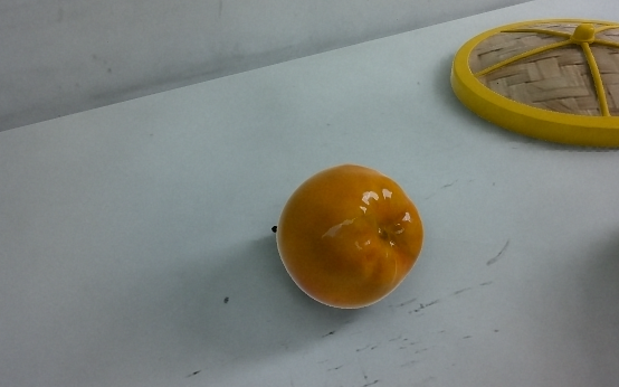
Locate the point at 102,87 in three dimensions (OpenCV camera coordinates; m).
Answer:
(-0.241, -0.123, 0.461)

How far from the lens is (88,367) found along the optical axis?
22.9cm

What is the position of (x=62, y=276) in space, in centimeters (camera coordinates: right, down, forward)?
(-17.5, 5.9, 28.2)

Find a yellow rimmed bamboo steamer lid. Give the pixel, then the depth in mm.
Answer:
[524, 90], 341 mm

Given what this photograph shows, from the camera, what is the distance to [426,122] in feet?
1.187

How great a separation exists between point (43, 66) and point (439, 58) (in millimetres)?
438

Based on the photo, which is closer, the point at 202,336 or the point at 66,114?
the point at 202,336

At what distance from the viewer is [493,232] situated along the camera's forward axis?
26.3cm

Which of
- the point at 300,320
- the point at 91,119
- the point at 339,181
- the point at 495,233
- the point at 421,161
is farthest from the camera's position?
the point at 91,119

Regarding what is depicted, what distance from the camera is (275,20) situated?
1.529ft

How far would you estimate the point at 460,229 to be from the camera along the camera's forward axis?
0.877 feet

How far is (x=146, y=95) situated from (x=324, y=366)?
0.399 meters

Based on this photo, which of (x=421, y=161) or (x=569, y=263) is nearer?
(x=569, y=263)

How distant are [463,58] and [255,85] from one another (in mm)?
225

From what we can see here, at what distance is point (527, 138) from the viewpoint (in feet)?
1.075

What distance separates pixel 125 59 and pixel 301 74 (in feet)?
0.655

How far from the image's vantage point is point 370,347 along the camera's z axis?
0.217 meters

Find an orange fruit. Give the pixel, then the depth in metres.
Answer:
(324,234), 0.191 metres

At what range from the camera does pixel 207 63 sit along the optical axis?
18.74 inches
